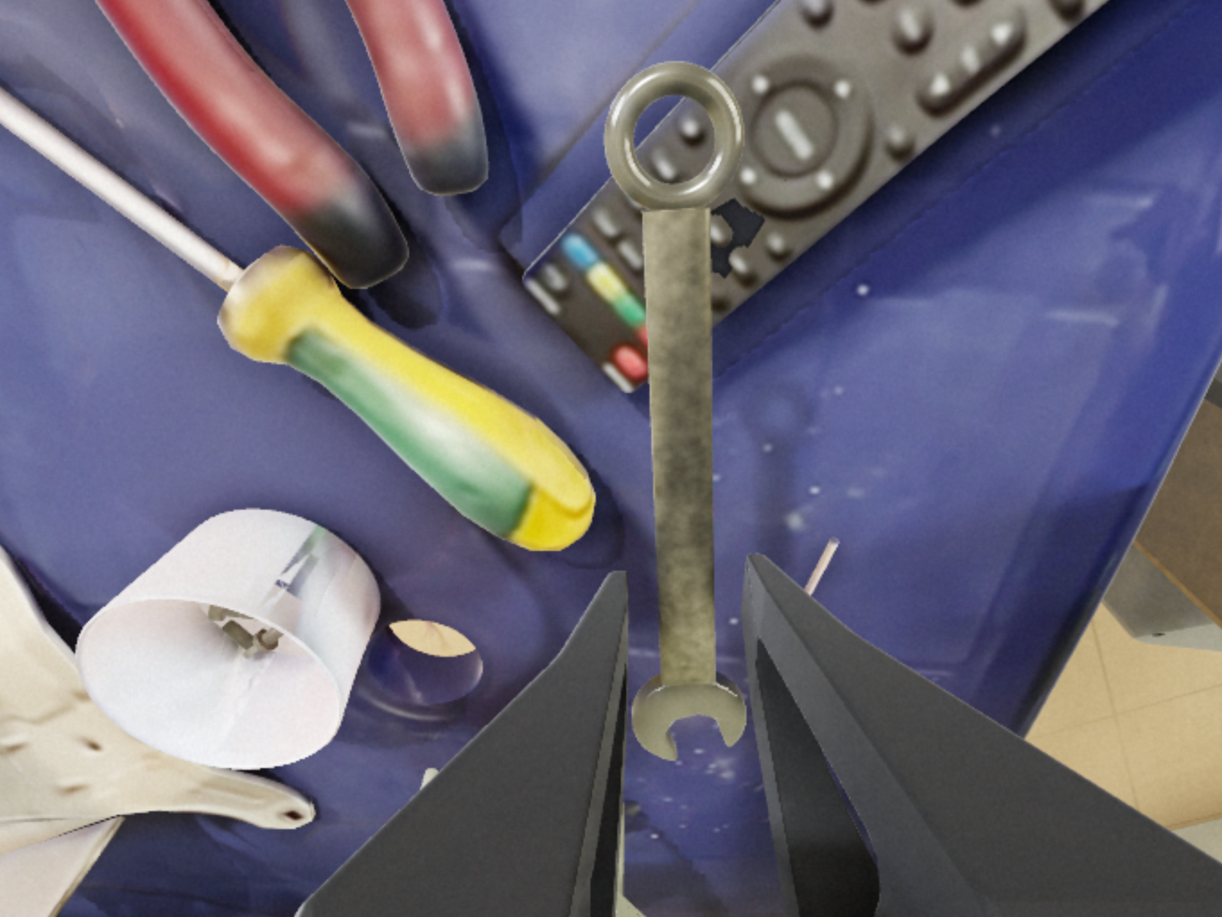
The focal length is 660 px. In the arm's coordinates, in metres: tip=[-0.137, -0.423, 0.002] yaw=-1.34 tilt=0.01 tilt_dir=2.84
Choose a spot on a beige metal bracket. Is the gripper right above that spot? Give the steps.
Beige metal bracket: at (58, 761)
Spot straight below the gripper: (669, 413)
Offset right in the image: about -0.206 m
Offset up in the image: about -0.126 m
Image right, in the arm's axes = (cos(yaw), sin(yaw)) = (cos(-1.34), sin(-1.34)) = (0.229, -0.973)
Image up, in the arm's axes = (-sin(yaw), cos(yaw)) = (0.973, 0.229)
Move = offset right * image right + offset up * image up = -0.206 * (0.229, -0.973) + (-0.126) * (0.973, 0.229) = (-0.170, 0.172) m
Goal = tip + move = (-0.137, -0.423) + (-0.170, 0.172) = (-0.307, -0.251) m
Length of the move = sqrt((-0.170)^2 + 0.172^2) = 0.242 m
Lined up (within 0.02 m)? 0.242 >= 0.02, so no
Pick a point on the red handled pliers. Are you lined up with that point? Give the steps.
Red handled pliers: at (250, 99)
Spot straight below the gripper: (669, 413)
Offset right in the image: about -0.086 m
Offset up in the image: about 0.078 m
Image right, in the arm's axes = (cos(yaw), sin(yaw)) = (cos(-1.34), sin(-1.34)) = (0.229, -0.973)
Image up, in the arm's axes = (-sin(yaw), cos(yaw)) = (0.973, 0.229)
Move = offset right * image right + offset up * image up = -0.086 * (0.229, -0.973) + 0.078 * (0.973, 0.229) = (0.056, 0.102) m
Goal = tip + move = (-0.137, -0.423) + (0.056, 0.102) = (-0.081, -0.321) m
Length of the move = sqrt(0.056^2 + 0.102^2) = 0.116 m
Lined up (within 0.02 m)? 0.116 >= 0.02, so no
